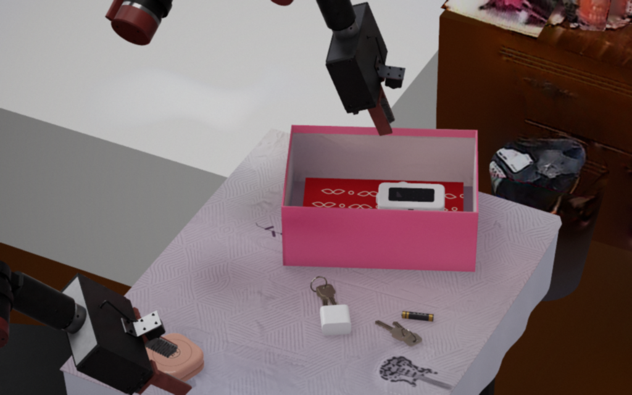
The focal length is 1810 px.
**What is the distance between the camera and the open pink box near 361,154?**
approximately 270 cm

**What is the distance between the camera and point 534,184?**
approximately 328 cm

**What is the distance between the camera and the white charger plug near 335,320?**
approximately 247 cm

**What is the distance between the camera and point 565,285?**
approximately 338 cm

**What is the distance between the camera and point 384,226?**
approximately 253 cm

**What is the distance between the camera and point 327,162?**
approximately 271 cm

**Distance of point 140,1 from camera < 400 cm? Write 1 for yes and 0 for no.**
1

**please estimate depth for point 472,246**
approximately 255 cm

